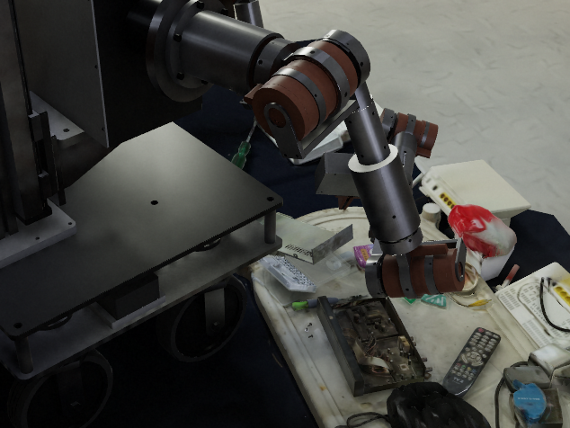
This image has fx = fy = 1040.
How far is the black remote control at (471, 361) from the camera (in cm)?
204.3
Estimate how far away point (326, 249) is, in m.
2.135
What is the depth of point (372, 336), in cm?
201.2
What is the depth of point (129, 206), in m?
1.740
